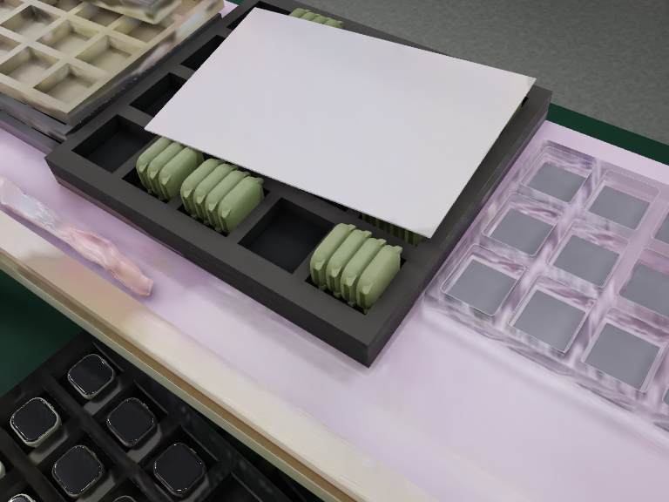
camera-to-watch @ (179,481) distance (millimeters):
605
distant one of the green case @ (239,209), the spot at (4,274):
spot at (4,274)
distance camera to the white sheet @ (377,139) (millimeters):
589
